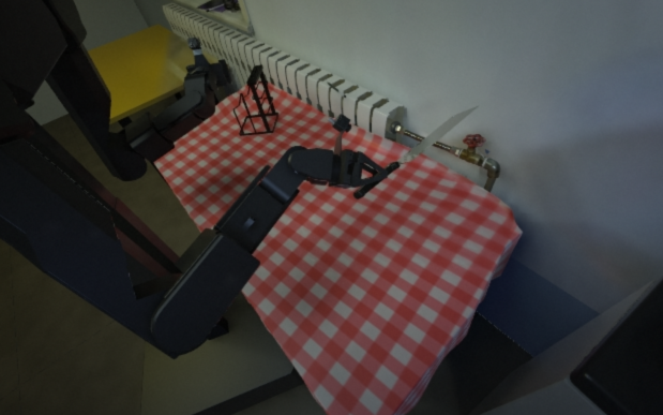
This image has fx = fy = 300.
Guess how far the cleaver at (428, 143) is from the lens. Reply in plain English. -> The cleaver at (428, 143) appears at a camera distance of 0.593 m.
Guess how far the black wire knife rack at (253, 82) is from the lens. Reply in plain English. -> The black wire knife rack at (253, 82) appears at a camera distance of 0.984 m.
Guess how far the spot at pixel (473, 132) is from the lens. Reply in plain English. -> The spot at pixel (473, 132) appears at a camera distance of 0.809 m.
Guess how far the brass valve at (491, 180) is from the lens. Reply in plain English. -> The brass valve at (491, 180) appears at a camera distance of 0.805 m.
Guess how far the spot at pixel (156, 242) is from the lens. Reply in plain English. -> The spot at pixel (156, 242) appears at a camera distance of 0.874 m.
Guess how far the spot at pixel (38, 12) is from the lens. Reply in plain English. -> The spot at pixel (38, 12) appears at a camera distance of 0.490 m.
